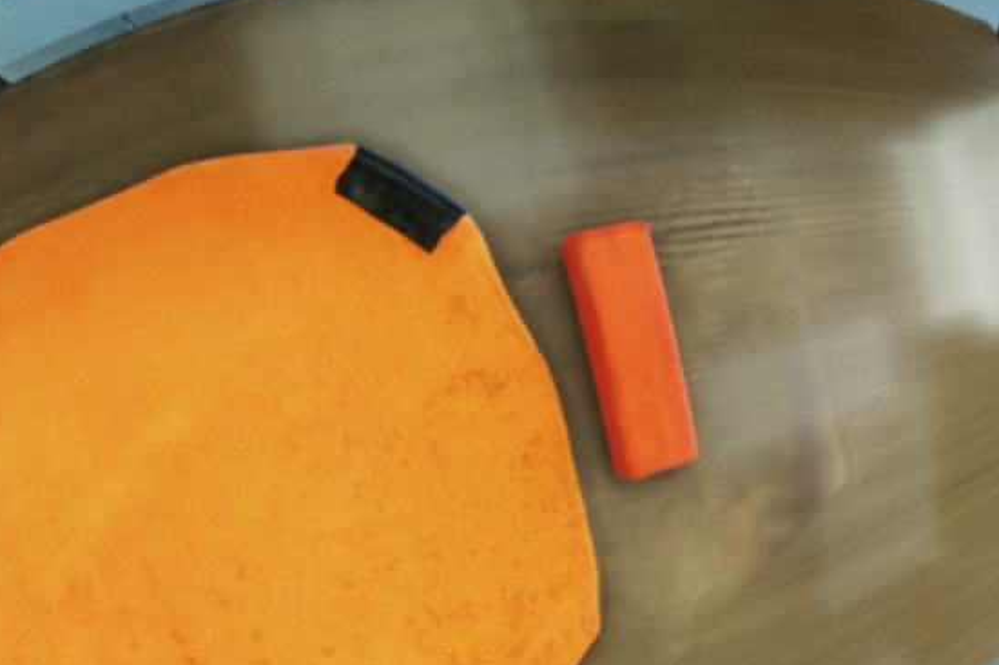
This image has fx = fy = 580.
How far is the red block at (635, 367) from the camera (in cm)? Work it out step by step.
Real span ≈ 8.6 cm
Endpoints: (602, 226), (660, 470)
Span in pixels = √((660 − 602)² + (470 − 226)²) = 251 px
Depth = focal length × real span ÷ span in pixels = 580 × 8.6 ÷ 251 = 19.9 cm
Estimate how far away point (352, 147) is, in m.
0.181
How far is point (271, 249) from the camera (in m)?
0.188
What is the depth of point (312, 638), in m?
0.203
